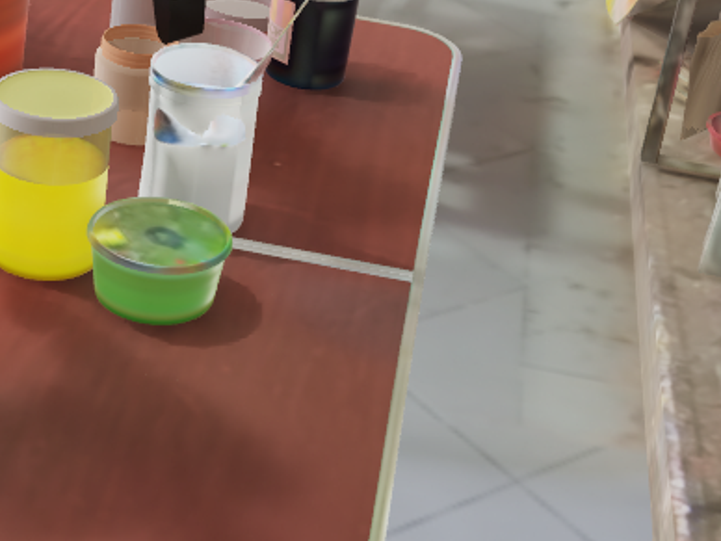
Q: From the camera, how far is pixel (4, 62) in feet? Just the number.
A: 5.4
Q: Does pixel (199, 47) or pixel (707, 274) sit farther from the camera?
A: pixel (707, 274)
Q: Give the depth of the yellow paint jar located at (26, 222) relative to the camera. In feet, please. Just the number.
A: 4.5
